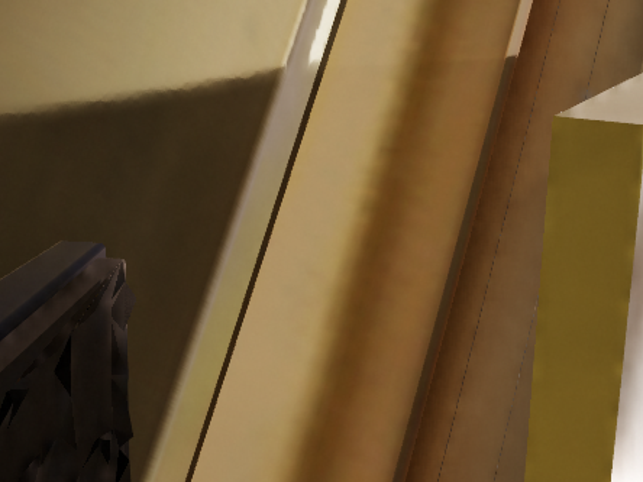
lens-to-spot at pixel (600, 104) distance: 11.4 cm
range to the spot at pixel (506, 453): 17.9 cm
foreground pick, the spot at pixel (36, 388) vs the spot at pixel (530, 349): the spot at pixel (36, 388)
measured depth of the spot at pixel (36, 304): 7.3 cm
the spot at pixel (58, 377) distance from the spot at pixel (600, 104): 6.7 cm
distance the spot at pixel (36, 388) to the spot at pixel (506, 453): 12.5 cm
